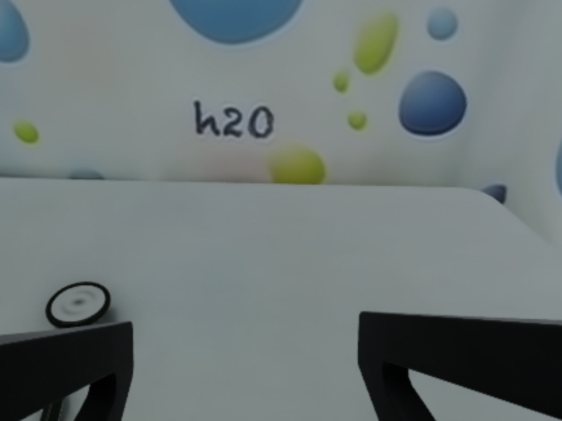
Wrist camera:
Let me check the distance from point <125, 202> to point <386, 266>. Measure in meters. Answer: 0.23 metres
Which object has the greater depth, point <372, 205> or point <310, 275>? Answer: Point <372, 205>
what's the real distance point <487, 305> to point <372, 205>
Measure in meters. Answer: 0.13 metres
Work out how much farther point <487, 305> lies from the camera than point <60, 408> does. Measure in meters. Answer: 0.10 metres
